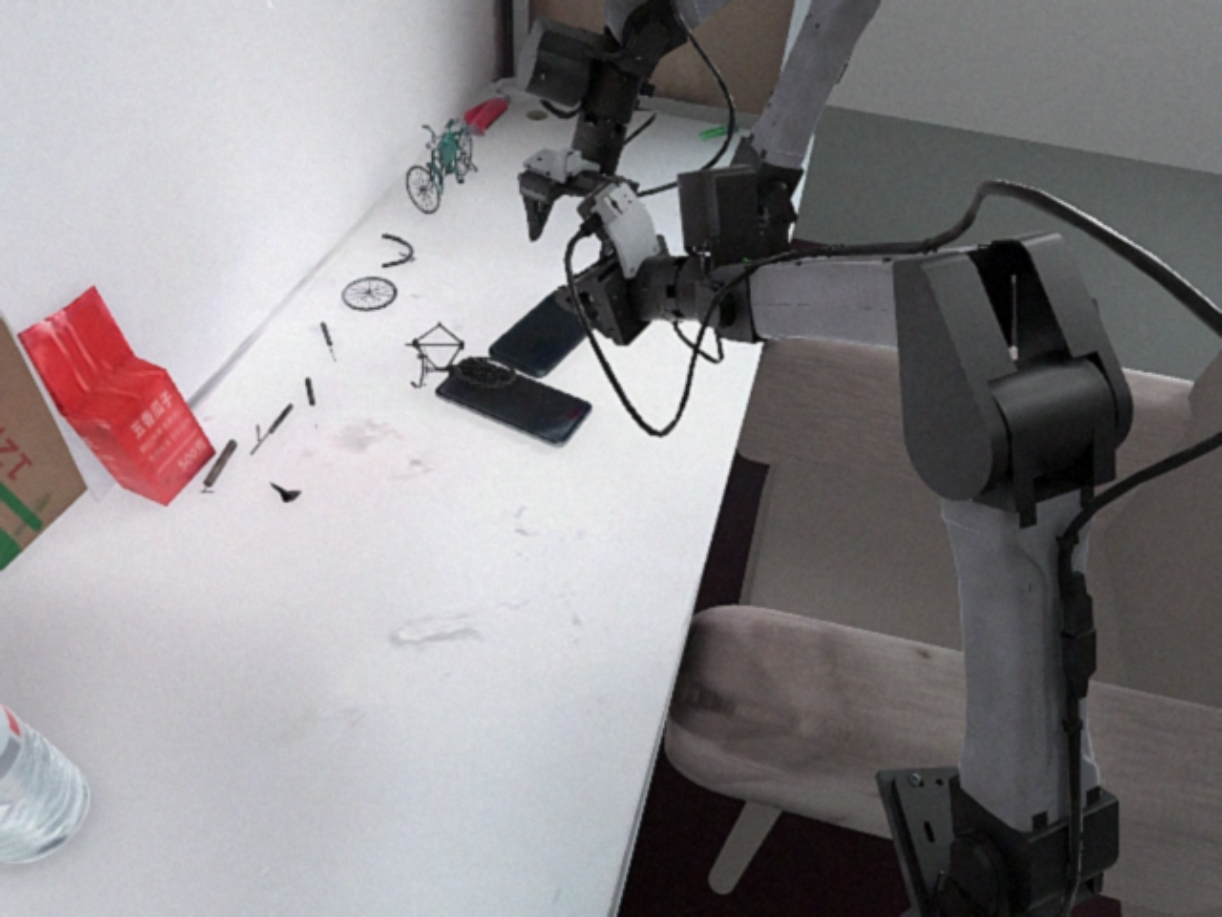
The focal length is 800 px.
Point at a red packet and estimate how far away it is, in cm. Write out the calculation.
Position in the image: (170, 442)
Endpoints: (49, 316), (188, 482)
Span in pixels = √((188 − 49)² + (482 − 316)²) = 217 px
Actual span ≈ 20.0 cm
Depth = focal length × actual span ÷ span in pixels = 800 × 20.0 ÷ 217 = 73.7 cm
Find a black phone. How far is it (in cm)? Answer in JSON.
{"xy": [518, 407], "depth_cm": 88.2}
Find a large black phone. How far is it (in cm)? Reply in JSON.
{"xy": [516, 346], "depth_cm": 94.5}
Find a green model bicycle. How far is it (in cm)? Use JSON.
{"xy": [443, 148], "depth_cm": 111.9}
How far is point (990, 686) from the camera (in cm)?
45.2
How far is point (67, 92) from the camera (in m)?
0.626
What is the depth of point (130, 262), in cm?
72.7
